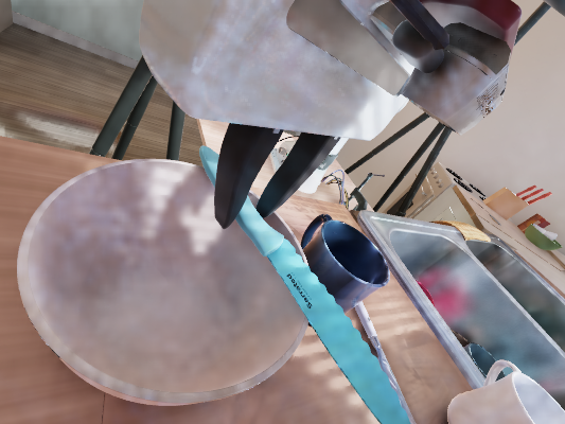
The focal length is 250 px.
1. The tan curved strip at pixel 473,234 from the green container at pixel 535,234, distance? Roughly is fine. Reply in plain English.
Roughly 84 centimetres in a straight line.
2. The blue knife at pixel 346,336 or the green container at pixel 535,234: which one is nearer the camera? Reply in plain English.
The blue knife is closest.
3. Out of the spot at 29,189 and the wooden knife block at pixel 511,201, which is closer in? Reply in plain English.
The spot at 29,189 is nearer.
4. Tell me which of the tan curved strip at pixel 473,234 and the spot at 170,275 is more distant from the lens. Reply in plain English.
The tan curved strip at pixel 473,234 lies farther out.
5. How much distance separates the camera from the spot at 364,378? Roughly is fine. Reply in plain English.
About 17 centimetres from the camera.
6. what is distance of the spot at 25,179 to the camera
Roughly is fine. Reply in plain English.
The depth is 24 centimetres.
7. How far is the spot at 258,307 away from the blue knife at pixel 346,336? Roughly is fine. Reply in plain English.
~8 centimetres
